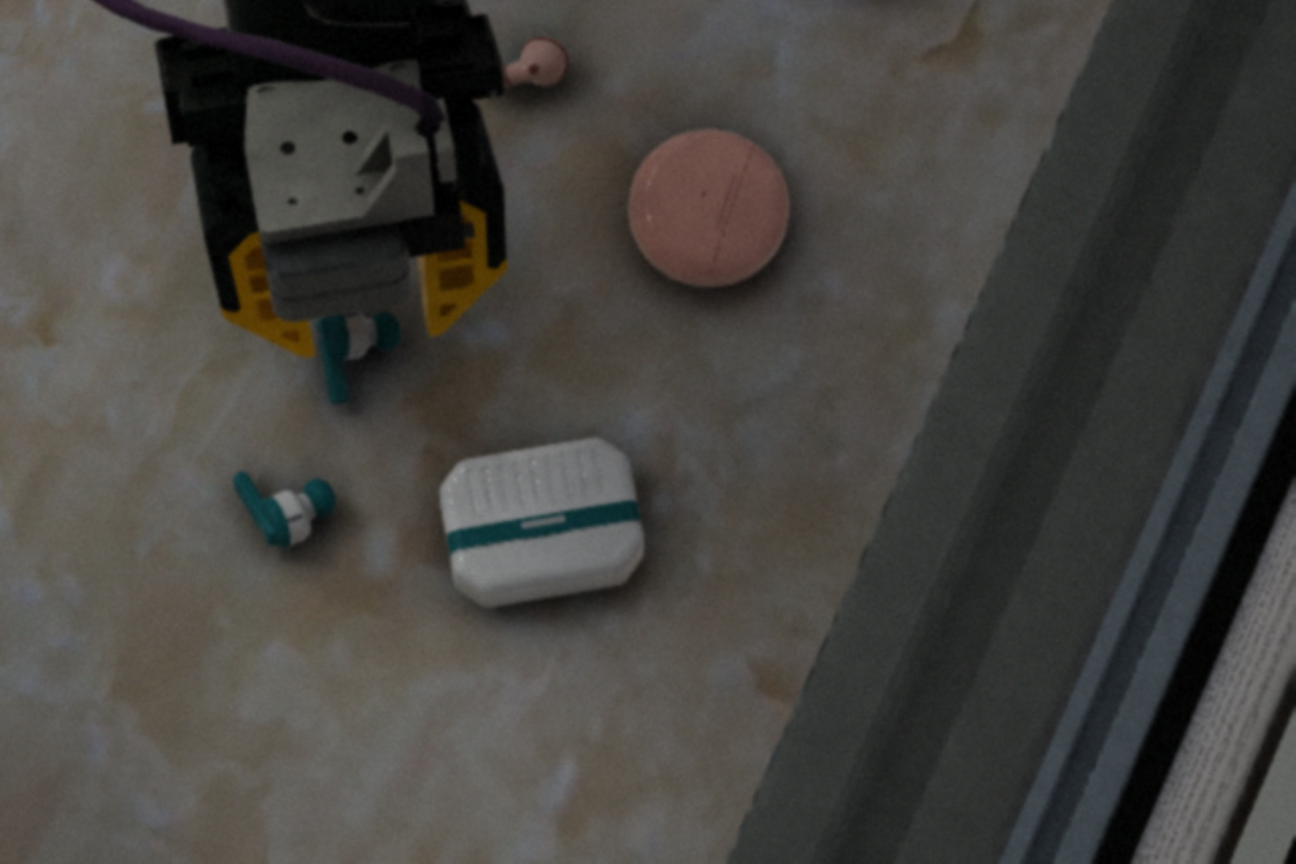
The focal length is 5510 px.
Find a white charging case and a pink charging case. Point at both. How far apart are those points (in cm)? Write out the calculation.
White charging case: at (537, 499), depth ≈ 172.2 cm
Pink charging case: at (701, 184), depth ≈ 175.4 cm
Offset across the image ≈ 11.3 cm
Depth offset = 175.4 − 172.2 = 3.2 cm
Straight-line distance = √(offset across the image² + depth offset²) = √(11.3² + 3.2²) = 11.7 cm
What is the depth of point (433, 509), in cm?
174.3
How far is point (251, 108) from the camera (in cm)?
163.5
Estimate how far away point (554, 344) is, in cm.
176.1
